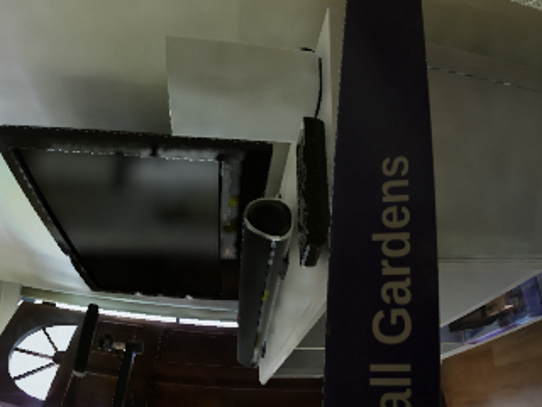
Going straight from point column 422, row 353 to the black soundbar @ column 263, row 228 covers 0.556 m.
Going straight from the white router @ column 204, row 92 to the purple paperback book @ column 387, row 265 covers 0.440 m.
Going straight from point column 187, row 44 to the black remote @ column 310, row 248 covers 0.307 m.
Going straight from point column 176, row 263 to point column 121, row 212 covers 0.279 m.
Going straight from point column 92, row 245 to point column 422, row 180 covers 1.098 m.
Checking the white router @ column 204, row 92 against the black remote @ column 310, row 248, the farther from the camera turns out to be the white router.
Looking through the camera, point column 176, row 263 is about 1.156 m away.
